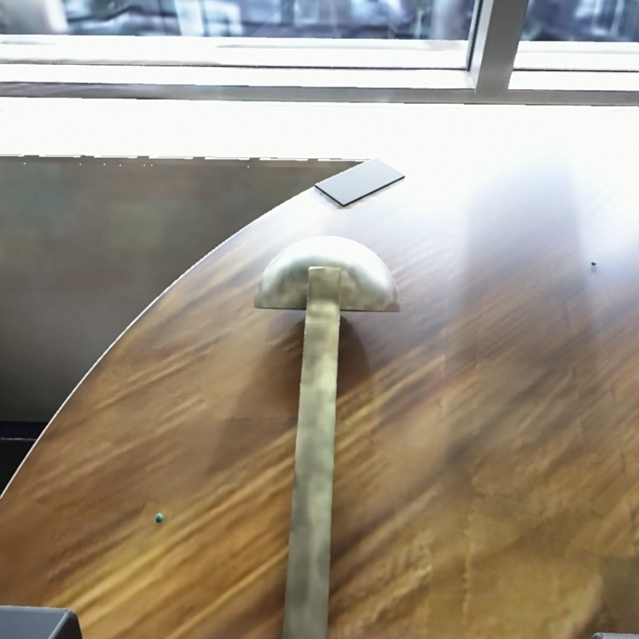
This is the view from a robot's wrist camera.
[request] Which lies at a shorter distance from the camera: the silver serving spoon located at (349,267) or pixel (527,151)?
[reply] The silver serving spoon located at (349,267)
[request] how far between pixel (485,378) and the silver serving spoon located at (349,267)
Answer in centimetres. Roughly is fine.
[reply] 8 centimetres
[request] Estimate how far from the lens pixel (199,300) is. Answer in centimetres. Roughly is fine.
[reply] 31 centimetres
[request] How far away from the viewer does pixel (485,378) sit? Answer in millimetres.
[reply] 276 millimetres
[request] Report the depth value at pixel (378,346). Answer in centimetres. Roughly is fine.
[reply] 29 centimetres
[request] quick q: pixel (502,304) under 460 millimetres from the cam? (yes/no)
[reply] Yes
